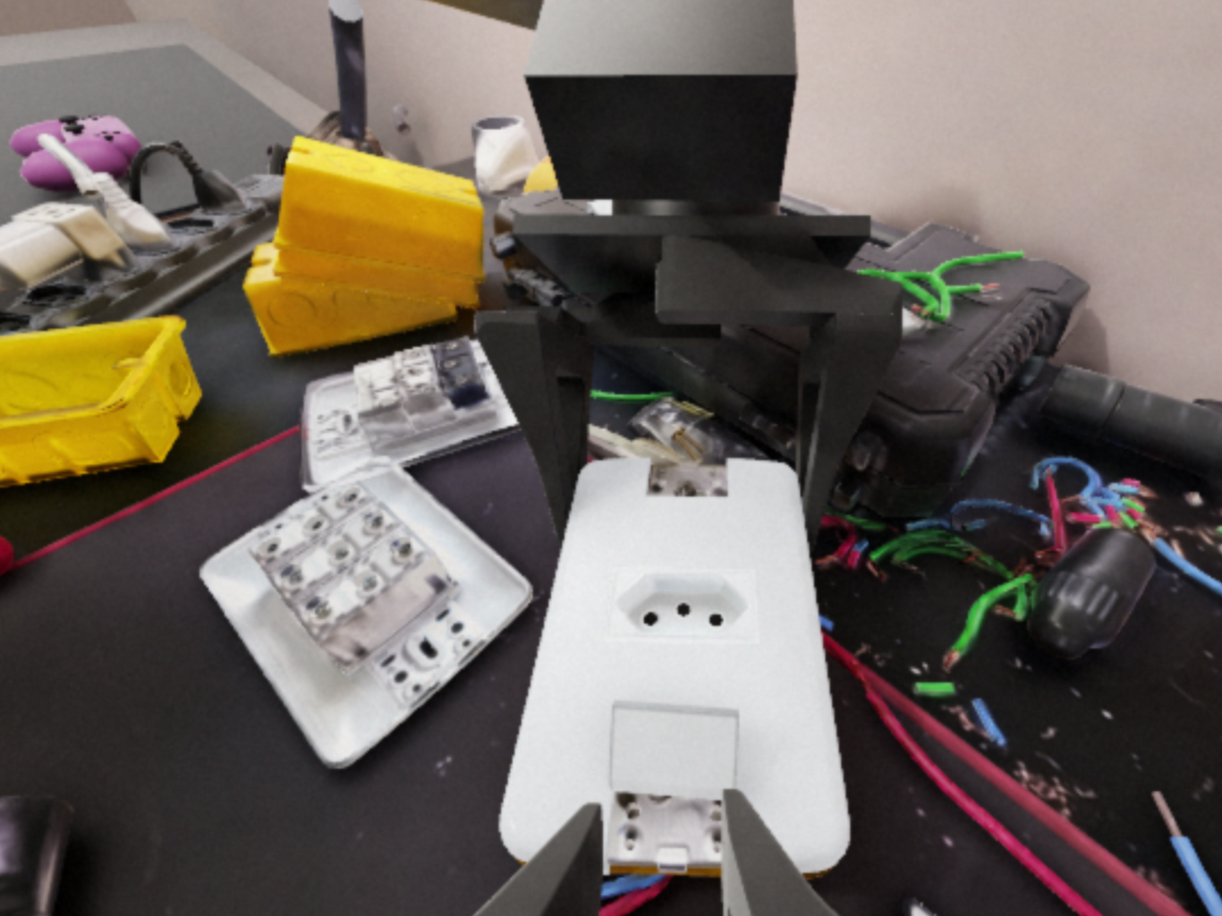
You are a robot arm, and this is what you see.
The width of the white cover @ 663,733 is 2.7 cm.
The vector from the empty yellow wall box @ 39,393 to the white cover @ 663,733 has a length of 38.3 cm.
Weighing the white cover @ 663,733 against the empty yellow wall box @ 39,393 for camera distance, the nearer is the white cover.
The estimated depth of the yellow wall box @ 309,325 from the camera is 32.7 cm.
